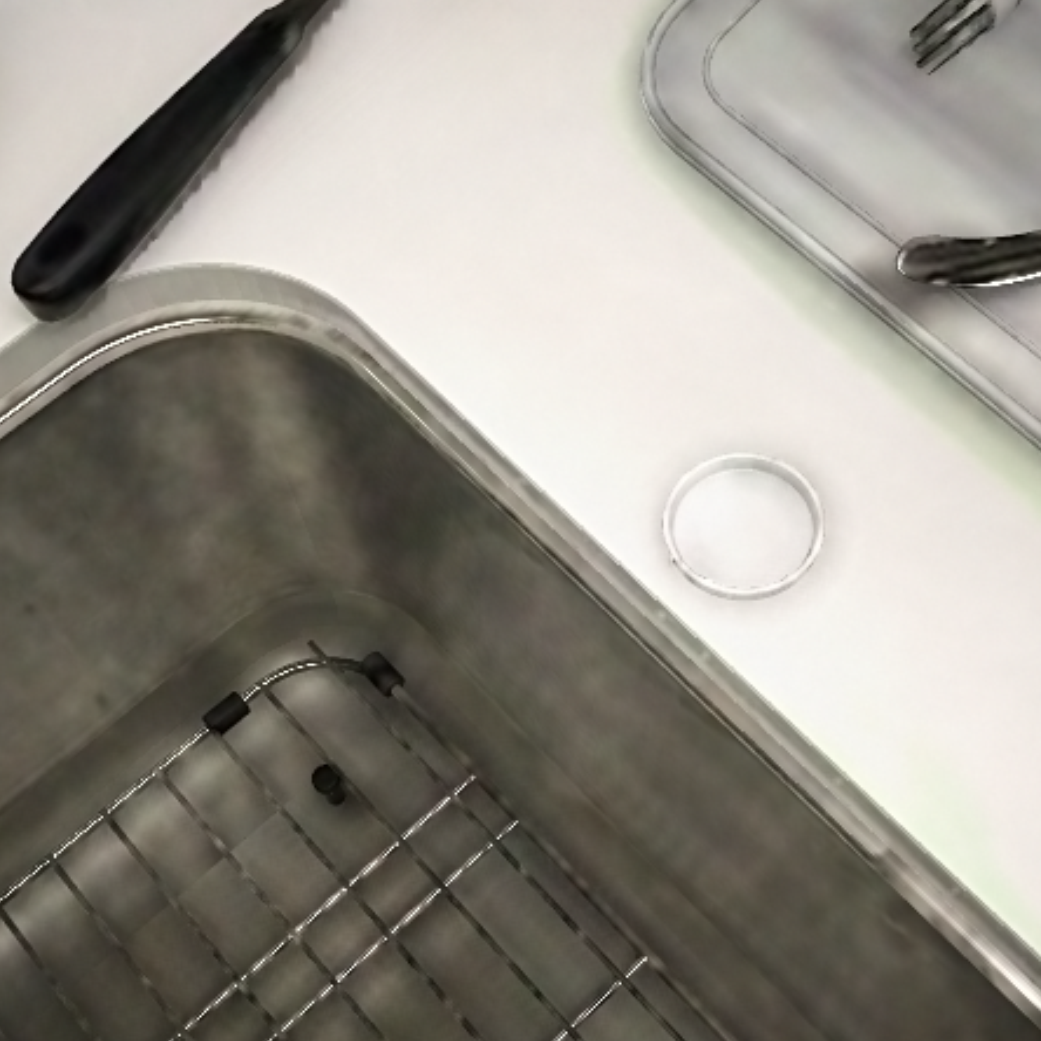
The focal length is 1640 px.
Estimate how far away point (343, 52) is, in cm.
54.9
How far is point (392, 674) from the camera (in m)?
0.679
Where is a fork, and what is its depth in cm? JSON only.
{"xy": [1002, 5], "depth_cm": 51.7}
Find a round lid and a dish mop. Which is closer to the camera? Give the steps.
Round lid: pixel (732, 538), depth ≈ 44.8 cm
Dish mop: pixel (137, 202), depth ≈ 50.2 cm
Depths: 44.8 < 50.2
Answer: round lid
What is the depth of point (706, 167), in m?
0.504
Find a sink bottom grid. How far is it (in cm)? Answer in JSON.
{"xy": [322, 779], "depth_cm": 66.3}
